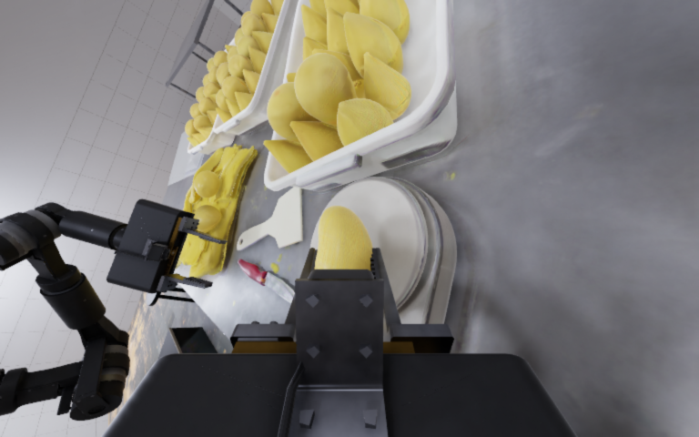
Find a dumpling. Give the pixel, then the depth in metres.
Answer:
(322,72), 0.232 metres

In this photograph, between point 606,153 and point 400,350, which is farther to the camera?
point 606,153

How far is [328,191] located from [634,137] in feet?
1.00

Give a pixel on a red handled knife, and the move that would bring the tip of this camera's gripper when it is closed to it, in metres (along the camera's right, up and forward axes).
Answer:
(267, 281), offset (-0.132, -0.074, 0.235)

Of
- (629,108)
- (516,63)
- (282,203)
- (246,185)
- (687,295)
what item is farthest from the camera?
(246,185)

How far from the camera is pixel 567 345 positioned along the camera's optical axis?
15.9cm

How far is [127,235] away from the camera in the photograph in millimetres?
411

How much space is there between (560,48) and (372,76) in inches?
6.52

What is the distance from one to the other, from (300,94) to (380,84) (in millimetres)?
91

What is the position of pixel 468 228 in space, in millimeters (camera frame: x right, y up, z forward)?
(106, -9, 222)

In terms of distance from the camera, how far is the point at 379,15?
30.1 cm

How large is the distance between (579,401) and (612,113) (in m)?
0.19

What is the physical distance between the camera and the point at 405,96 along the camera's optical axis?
0.932 feet

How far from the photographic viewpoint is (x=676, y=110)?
15.6 centimetres

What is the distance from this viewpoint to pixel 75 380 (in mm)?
497

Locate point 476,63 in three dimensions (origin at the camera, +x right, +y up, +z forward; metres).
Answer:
(0.135, 0.165, 0.263)

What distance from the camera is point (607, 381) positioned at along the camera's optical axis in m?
0.14

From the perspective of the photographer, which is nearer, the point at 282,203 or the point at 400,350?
the point at 400,350

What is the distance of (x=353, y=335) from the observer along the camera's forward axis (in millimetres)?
77
